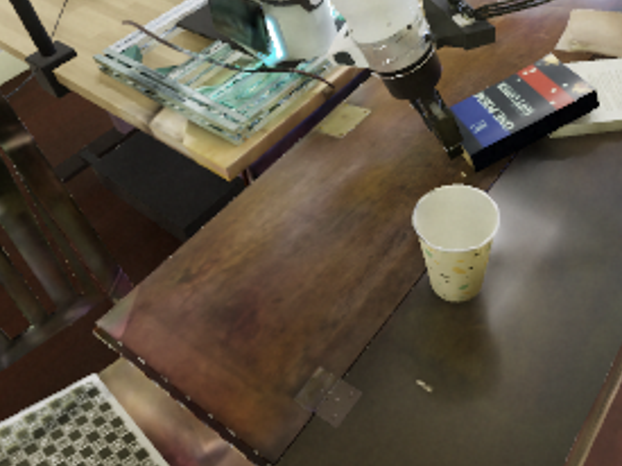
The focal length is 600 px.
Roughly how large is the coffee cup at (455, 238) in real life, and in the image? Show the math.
Actual span ~ 12.7 cm
Edge pixels: (455, 185), (455, 300)
Span in pixels = 300 - 185 = 115 px
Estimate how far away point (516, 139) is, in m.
0.802
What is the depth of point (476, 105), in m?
0.860
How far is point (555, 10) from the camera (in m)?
1.099
